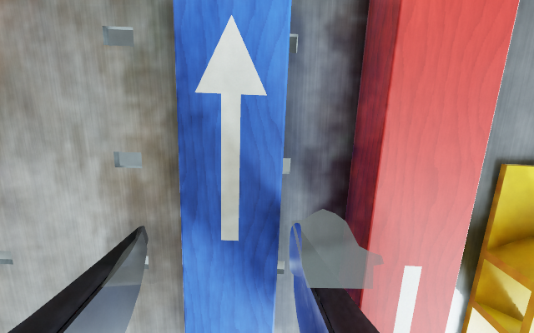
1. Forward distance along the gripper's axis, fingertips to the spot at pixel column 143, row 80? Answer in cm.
Around 3.2 cm.
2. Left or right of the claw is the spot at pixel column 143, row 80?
Left.
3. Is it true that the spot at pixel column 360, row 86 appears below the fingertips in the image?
No.
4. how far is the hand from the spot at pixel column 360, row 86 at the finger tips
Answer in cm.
Around 8.2 cm.
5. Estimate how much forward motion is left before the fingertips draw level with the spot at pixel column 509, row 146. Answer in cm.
Around 1.7 cm.
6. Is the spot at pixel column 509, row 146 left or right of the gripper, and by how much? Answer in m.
0.123 m right.
